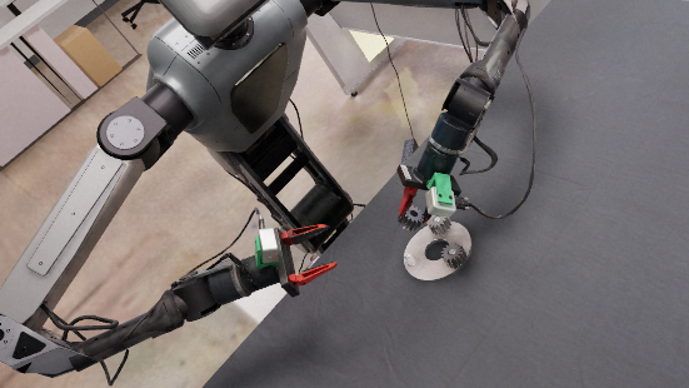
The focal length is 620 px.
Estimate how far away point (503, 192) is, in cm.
122.3
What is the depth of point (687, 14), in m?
1.362
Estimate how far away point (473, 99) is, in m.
0.974
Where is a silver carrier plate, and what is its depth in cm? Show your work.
Position in the image: (413, 255)
Edges: (404, 259), (472, 246)
Size in pixels = √((472 − 404)² + (259 − 246)²) = 69 px
True size ≈ 13.1 cm
Depth = focal length × true size ÷ size in pixels = 620 × 13.1 ÷ 69 = 117.7 cm
